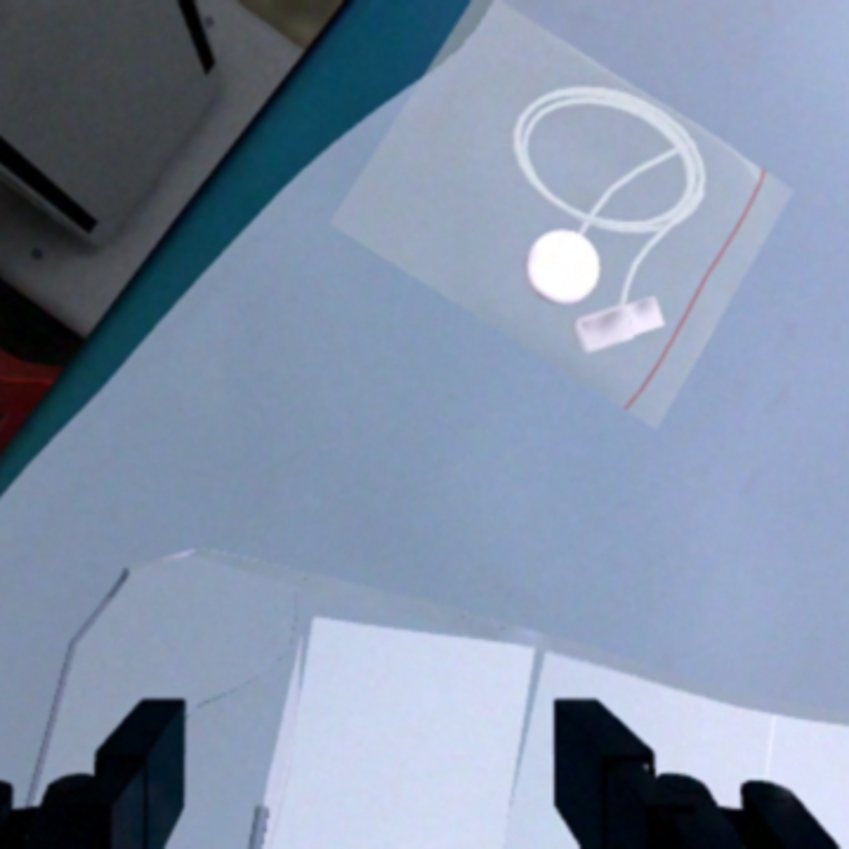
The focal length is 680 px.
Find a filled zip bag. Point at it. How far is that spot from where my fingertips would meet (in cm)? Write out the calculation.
Where the fingertips would meet: at (371, 760), depth ≈ 11.0 cm
Filled zip bag: at (496, 199), depth ≈ 26.1 cm
Forward = object depth - fingertip depth = 26.1 - 11.0 = 15.1 cm
Right of the fingertips ≈ 5.4 cm
Down from the fingertips ≈ -14.1 cm
Straight-line distance = √(forward² + right² + down²) = √(15.1² + 5.4² + (-14.1)²) = 21.4 cm
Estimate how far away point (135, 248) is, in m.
0.72
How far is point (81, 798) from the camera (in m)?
0.08
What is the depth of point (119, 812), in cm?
8.2
